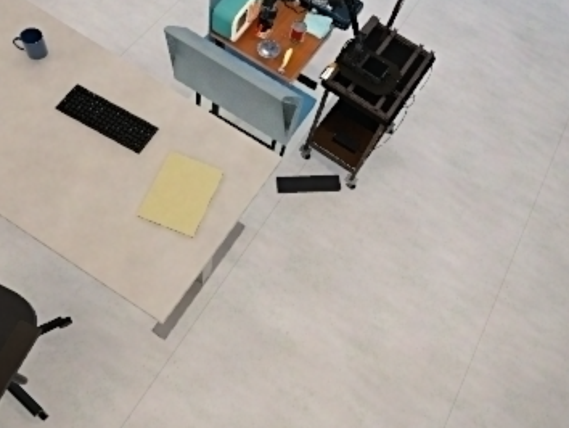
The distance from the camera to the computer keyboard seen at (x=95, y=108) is 6.6 feet.
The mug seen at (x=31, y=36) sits 6.7 feet from the camera.
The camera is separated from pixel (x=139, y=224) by 6.1 feet.
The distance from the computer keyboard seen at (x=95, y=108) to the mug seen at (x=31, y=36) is 1.3 feet.
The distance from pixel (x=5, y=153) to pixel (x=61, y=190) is 0.8 feet.
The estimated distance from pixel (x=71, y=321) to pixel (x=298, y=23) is 5.3 feet.
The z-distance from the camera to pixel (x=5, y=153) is 6.2 feet.
